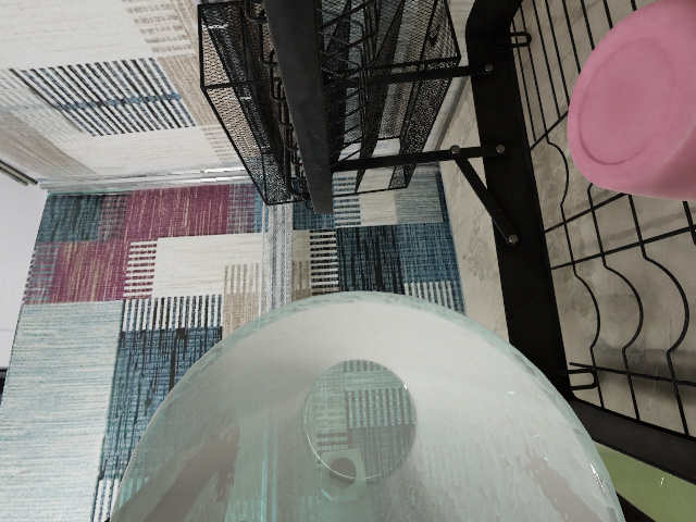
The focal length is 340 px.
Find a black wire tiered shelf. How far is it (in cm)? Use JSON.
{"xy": [251, 67], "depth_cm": 42.6}
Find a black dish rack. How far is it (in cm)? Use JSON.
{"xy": [513, 195], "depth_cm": 34.3}
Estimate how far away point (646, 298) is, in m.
0.26
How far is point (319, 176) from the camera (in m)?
0.24
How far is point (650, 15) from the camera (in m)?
0.10
